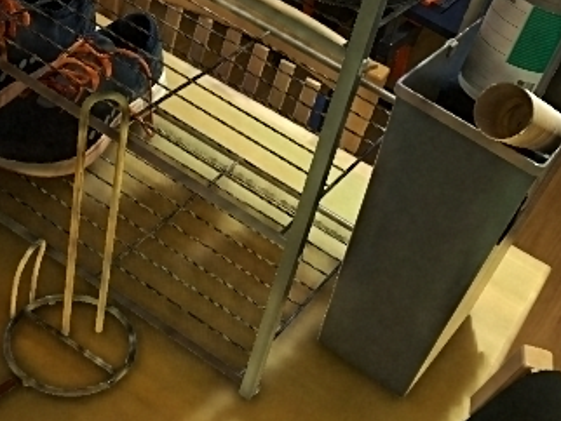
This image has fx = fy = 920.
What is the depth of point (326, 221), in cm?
117.1
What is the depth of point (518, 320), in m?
1.123
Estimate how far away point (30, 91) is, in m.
1.062
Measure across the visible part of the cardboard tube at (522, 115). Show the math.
Physical size ≈ 4.2 cm
Edges: (504, 142), (536, 96)
Apparent size = √((536 - 504)² + (142 - 96)²) = 56 px
